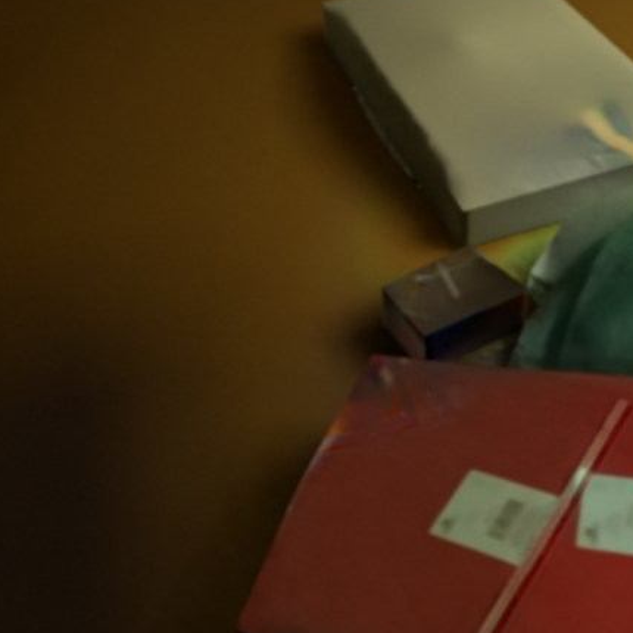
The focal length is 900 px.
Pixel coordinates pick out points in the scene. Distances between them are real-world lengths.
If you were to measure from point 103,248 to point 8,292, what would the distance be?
8.5 cm

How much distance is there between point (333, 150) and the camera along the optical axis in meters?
0.800

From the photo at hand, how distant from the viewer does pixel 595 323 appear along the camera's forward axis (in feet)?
1.891

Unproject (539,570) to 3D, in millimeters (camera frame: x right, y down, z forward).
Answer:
(109, 126, 438)

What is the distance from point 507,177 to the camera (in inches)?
26.85

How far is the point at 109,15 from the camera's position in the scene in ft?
3.261

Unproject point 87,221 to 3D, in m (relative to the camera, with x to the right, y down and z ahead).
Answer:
(-0.196, -0.079, 0.765)

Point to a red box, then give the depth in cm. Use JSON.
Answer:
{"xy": [393, 514], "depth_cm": 46.6}

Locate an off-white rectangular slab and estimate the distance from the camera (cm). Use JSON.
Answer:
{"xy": [476, 84], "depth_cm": 73.0}

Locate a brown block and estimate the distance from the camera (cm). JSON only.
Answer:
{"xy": [454, 315], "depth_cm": 60.4}

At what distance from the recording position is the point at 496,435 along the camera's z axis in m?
0.495

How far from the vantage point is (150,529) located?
0.556m

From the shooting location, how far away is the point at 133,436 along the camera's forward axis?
607 millimetres

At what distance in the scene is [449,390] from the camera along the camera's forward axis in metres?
0.519
